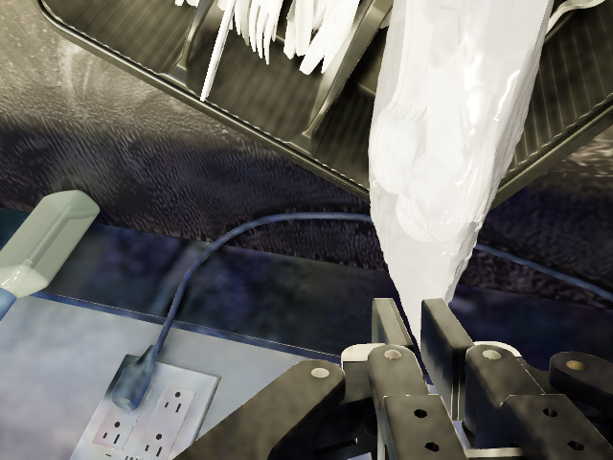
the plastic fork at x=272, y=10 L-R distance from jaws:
0.052 meters left
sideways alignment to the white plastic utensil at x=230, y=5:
0.074 meters left
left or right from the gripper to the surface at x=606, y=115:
right
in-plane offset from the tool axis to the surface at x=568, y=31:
0.115 meters right, 0.110 meters up
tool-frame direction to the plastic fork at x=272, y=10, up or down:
up
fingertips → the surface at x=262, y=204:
0.349 meters
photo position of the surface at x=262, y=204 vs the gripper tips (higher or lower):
higher
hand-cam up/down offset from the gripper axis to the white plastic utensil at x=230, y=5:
0.121 meters up
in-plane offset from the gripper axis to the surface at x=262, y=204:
0.075 meters left, 0.032 meters down
